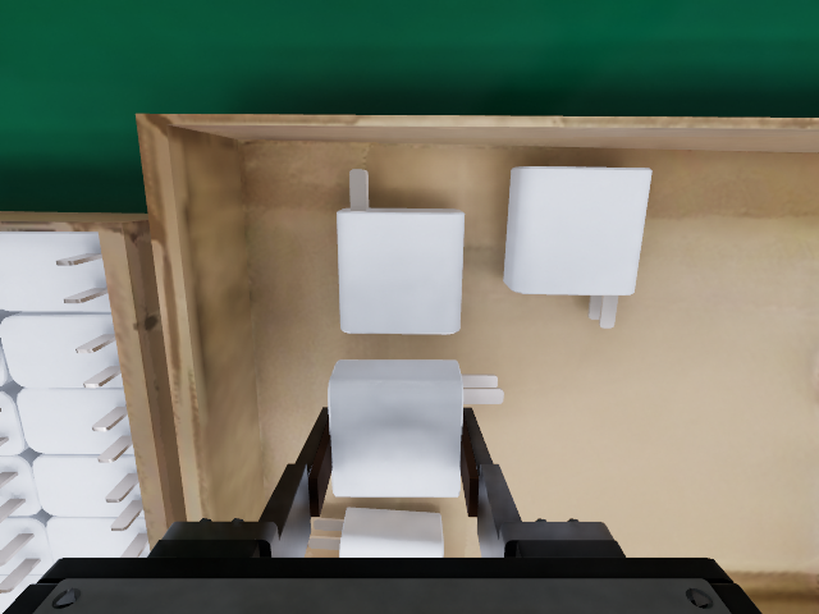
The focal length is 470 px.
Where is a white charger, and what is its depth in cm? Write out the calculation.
Location: (413, 447)
Endpoints: (415, 359), (415, 495)
Size in pixels = 495 − 359 = 136 px
True size ≈ 5.2 cm
Distance from the camera = focal length × true size ÷ size in pixels = 470 × 5.2 ÷ 136 = 18.0 cm
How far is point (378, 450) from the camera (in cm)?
17.5
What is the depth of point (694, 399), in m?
0.231
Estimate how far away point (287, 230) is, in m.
0.209
